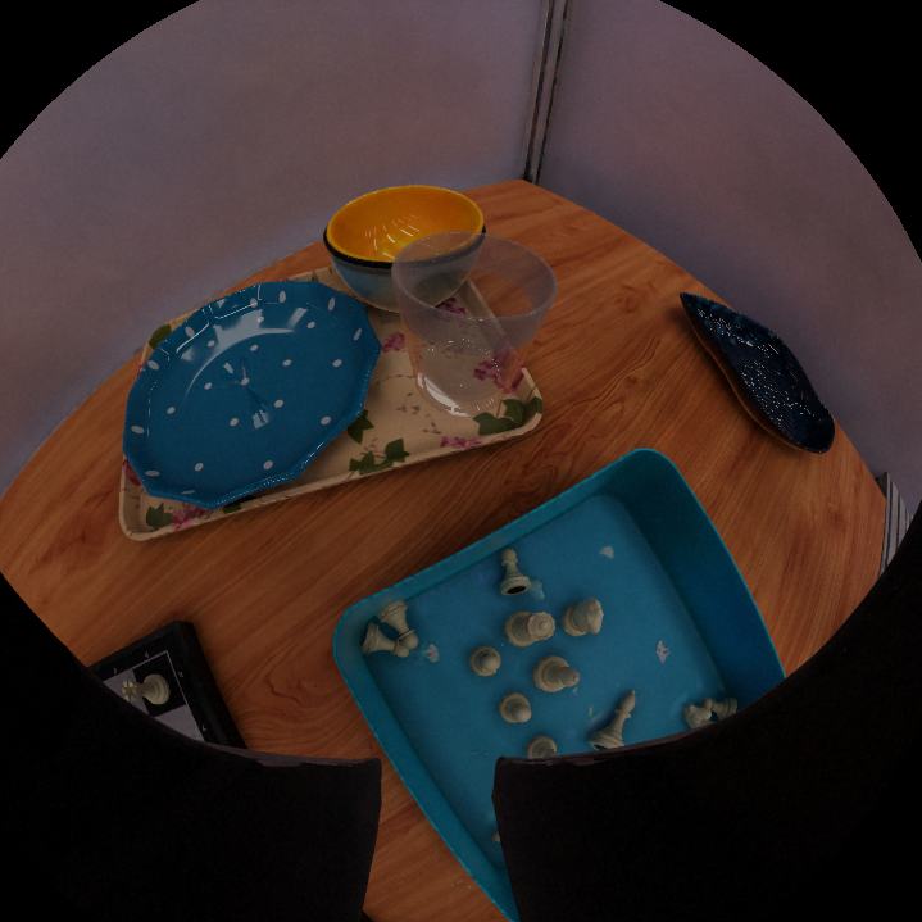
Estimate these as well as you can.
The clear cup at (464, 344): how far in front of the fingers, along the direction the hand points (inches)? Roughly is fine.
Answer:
about 4 in
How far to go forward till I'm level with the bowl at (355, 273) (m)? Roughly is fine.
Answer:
about 0.15 m
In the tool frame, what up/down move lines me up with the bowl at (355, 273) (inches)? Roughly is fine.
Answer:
8 in up
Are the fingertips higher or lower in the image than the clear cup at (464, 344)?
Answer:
lower
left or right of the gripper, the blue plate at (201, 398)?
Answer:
left
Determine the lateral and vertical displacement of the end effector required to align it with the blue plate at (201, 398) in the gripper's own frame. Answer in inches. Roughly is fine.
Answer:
7 in to the left, 5 in up
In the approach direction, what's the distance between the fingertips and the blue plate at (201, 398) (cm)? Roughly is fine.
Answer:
about 17 cm
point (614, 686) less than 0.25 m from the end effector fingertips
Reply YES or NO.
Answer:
YES
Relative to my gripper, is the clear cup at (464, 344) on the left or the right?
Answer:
right
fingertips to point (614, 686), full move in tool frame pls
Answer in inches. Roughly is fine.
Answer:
4 in to the right, 2 in down, 4 in forward
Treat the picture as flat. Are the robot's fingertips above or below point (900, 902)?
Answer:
above
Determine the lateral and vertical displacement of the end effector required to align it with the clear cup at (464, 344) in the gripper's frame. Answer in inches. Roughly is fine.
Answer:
1 in to the right, 5 in up
